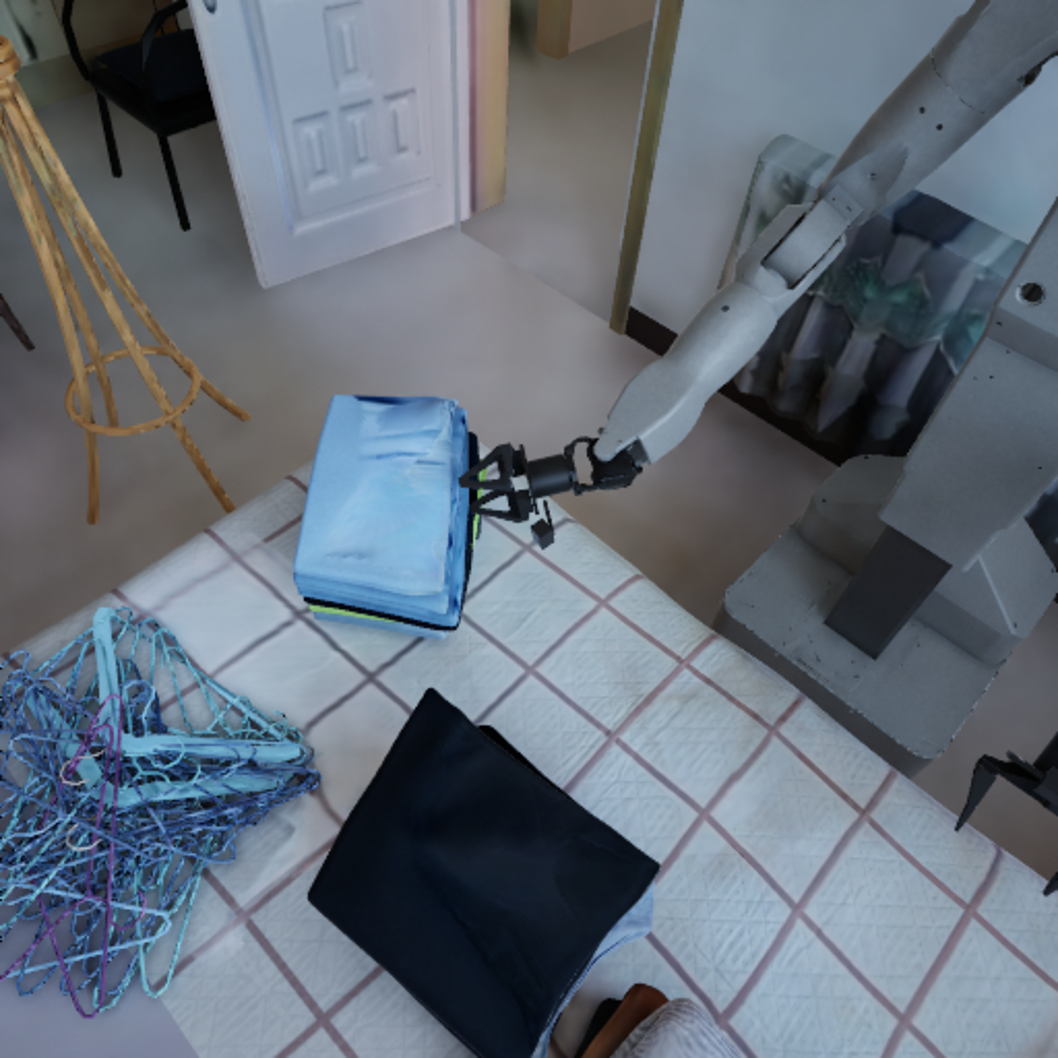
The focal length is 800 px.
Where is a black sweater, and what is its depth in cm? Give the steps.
Location: (476, 842)
Opposite edges: (361, 797), (580, 967)
Apparent span = sqrt((580 - 361)^2 + (967 - 797)^2) = 277 px
Physical span: about 29.4 cm
Distance = focal length * physical span / apparent span = 800 * 29.4 / 277 = 84.9 cm
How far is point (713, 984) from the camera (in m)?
0.996
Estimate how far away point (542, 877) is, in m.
0.862
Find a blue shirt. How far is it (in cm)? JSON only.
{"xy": [414, 629], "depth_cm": 125.9}
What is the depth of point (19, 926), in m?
0.994
